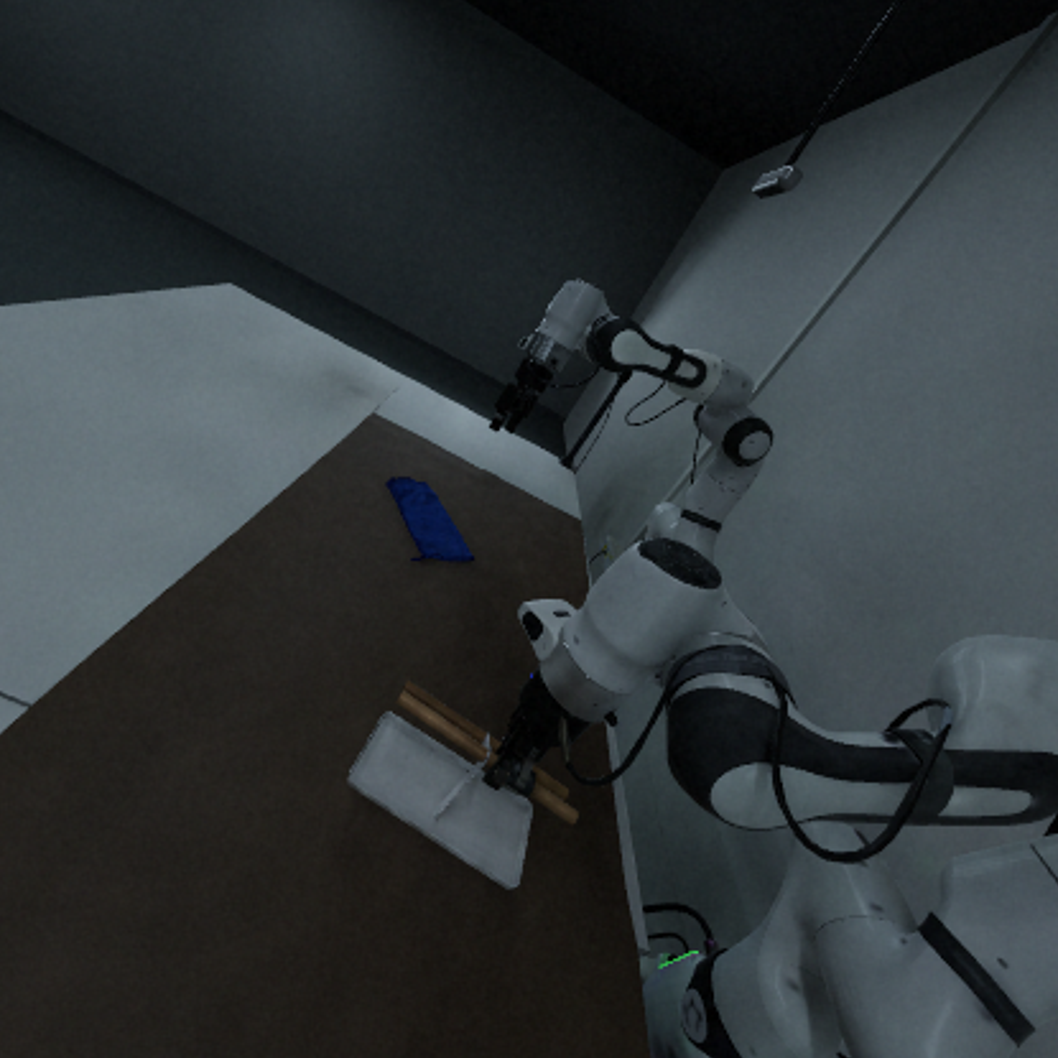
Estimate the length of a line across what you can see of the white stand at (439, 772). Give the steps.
Real span ~ 24.2 cm
Edge pixels: (374, 730), (527, 830)
Apparent span = sqrt((527 - 374)**2 + (830 - 730)**2) = 183 px
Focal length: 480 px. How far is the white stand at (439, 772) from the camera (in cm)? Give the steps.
Distance = focal length * real span / apparent span = 480 * 24.2 / 183 = 63.5 cm
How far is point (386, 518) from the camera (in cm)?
113.4
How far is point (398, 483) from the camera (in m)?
1.26
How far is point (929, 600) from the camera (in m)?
1.06
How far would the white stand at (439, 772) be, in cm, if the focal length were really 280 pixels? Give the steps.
Distance = focal length * real span / apparent span = 280 * 24.2 / 183 = 37.0 cm
